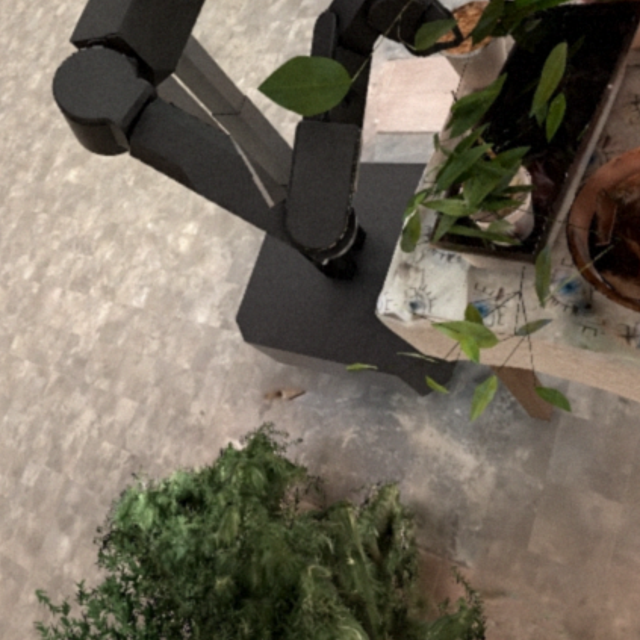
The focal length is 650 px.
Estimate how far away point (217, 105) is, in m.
1.31
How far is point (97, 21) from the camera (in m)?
0.93
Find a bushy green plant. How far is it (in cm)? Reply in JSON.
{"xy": [220, 596], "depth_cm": 113.4}
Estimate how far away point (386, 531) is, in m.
1.56
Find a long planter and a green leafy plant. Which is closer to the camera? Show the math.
Long planter: at (586, 73), depth ≈ 93.8 cm
Green leafy plant: at (316, 88), depth ≈ 77.5 cm
Depths: 77.5 < 93.8
Closer to the camera: green leafy plant
